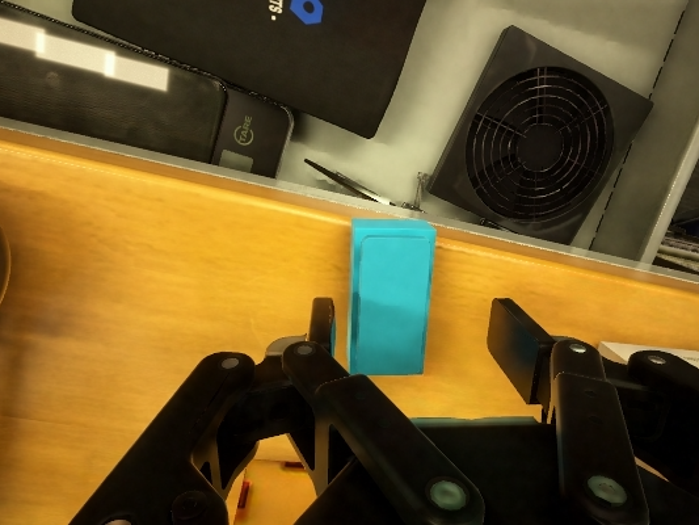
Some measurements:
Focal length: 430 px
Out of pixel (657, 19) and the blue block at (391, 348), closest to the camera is the blue block at (391, 348).
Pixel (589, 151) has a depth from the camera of 33.1cm.
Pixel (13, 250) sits 17.8cm from the camera.
